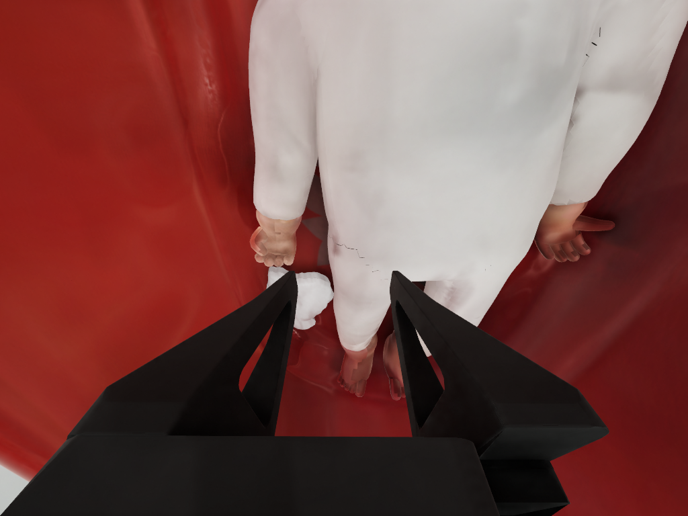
Prompt: Depth reading at the spot at (x=356, y=211)? (Unit: inches)
Response: 5.4 in

Prompt: Depth reading at the spot at (x=650, y=388)? (Unit: inches)
Response: 6.6 in

Prompt: Depth reading at the spot at (x=686, y=353)? (Unit: inches)
Response: 5.9 in

Prompt: Depth reading at the spot at (x=235, y=282)? (Unit: inches)
Response: 10.2 in

